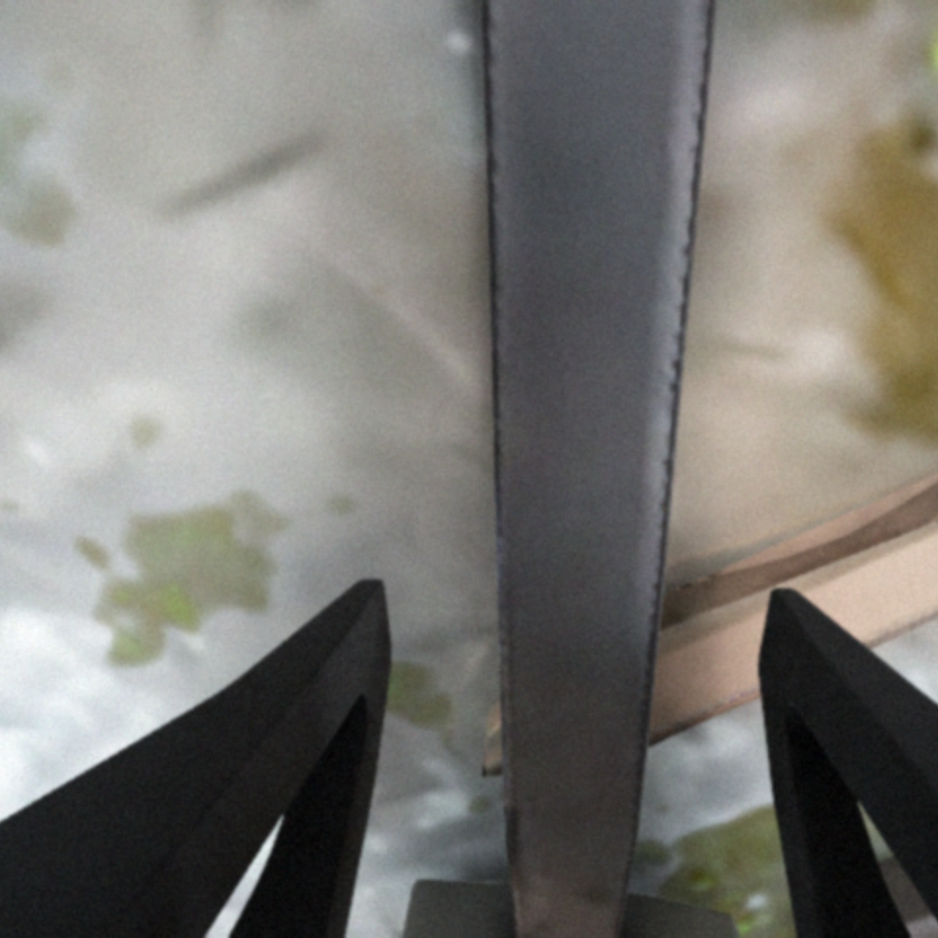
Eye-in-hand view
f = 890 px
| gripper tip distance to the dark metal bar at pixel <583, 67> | 3 in |
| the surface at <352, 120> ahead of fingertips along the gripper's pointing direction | 2 in |
